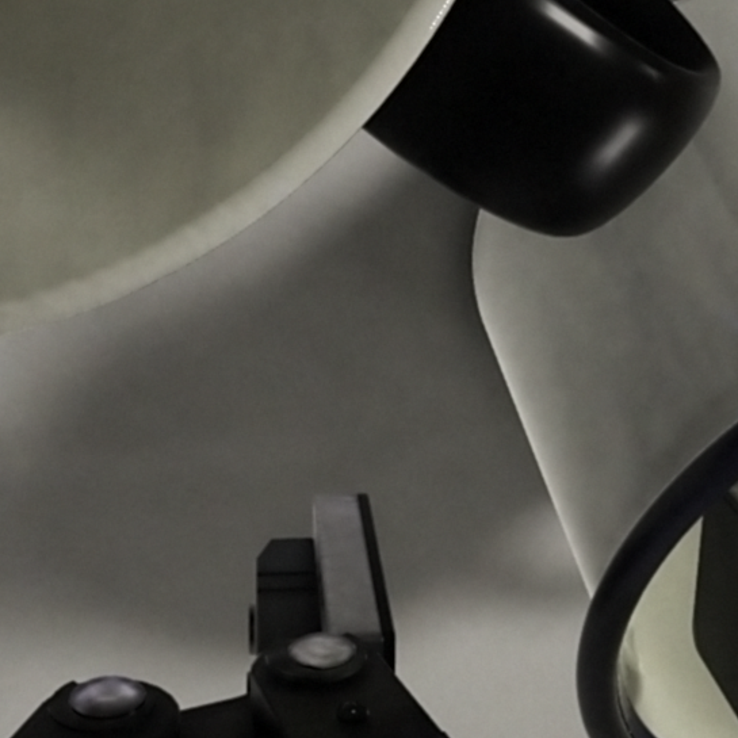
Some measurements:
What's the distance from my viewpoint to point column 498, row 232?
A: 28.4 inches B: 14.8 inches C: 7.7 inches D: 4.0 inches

C

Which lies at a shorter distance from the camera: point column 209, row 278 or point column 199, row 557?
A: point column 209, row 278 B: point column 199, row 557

A

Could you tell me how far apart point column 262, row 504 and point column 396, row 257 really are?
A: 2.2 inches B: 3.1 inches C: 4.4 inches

A

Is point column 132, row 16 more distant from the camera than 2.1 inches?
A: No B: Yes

B

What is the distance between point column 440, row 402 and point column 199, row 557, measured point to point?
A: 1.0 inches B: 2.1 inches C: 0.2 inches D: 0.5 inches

B

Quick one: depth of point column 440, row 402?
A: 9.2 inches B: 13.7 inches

A

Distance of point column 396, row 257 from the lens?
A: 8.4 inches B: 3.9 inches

A

